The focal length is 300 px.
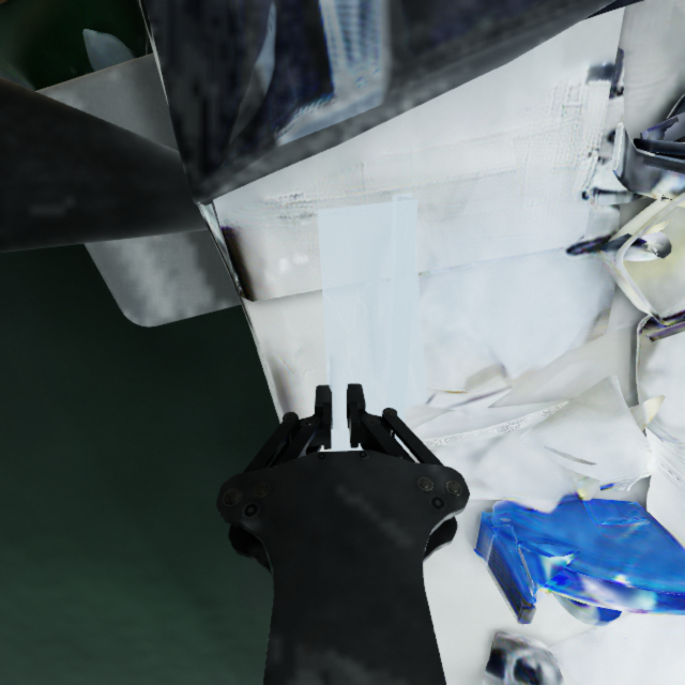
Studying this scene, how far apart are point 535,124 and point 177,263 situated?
26.93 inches

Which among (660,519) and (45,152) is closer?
(45,152)

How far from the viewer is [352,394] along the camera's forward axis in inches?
6.22

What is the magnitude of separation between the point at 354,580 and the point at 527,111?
0.970 feet

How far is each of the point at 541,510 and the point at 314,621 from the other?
0.400 metres

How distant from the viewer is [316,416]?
0.476ft

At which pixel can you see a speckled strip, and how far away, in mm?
[516, 422], 321 mm

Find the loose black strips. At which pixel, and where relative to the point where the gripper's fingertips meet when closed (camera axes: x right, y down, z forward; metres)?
[650, 167], offset (0.226, -0.154, 0.045)

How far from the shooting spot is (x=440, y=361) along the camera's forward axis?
295 millimetres

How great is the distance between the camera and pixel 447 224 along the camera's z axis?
244 mm

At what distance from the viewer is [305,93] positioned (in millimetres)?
151

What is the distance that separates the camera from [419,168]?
0.229 meters

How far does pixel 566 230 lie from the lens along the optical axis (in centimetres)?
24.8

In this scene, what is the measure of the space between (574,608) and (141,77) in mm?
1048

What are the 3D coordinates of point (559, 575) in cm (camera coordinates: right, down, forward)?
(26.5, 28.4, 37.0)

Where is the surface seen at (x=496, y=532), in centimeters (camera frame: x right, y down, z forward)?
(18.4, 22.7, 36.3)

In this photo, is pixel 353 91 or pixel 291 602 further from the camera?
pixel 353 91

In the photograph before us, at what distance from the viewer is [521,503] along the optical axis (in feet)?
1.222
